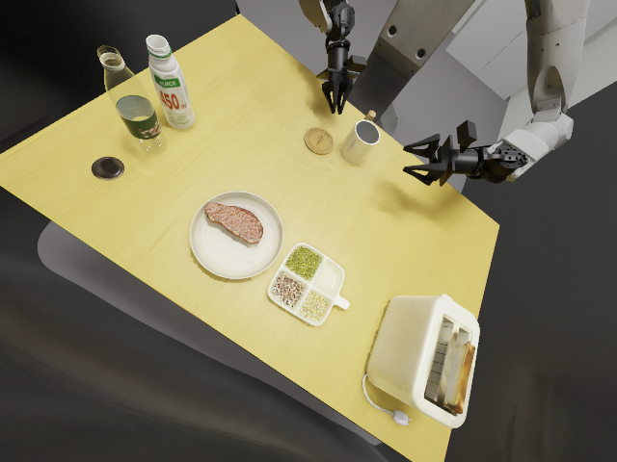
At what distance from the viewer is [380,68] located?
90.2cm

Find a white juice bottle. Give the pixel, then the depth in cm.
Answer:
(160, 62), 43.4 cm

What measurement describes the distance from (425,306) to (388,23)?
86.9 cm

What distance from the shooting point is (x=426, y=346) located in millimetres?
440

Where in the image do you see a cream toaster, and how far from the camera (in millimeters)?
(421,381), 416 millimeters

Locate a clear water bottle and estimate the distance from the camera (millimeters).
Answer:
[129,105], 411 millimeters

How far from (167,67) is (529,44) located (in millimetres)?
992

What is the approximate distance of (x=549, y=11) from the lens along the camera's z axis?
599 mm

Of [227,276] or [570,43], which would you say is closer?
[227,276]

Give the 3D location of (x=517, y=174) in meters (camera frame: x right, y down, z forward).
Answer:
(0.471, -0.127, 0.512)

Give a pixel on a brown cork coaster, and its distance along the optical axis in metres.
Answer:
[314,137], 0.705 metres

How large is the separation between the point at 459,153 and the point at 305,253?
433mm

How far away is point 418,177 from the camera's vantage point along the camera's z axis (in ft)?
1.839

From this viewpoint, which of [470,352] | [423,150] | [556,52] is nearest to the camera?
[470,352]

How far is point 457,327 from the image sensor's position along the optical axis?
0.477 metres

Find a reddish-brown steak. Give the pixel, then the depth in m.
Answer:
(246, 228), 0.533 m

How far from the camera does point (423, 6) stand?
0.663 meters

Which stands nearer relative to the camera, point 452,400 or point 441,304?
point 452,400

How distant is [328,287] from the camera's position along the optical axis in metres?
0.584

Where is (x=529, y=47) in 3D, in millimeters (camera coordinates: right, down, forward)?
(662, -549, 678)

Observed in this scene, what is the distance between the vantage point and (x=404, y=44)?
756mm

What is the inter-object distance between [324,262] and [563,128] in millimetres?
815

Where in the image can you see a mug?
(352, 151)
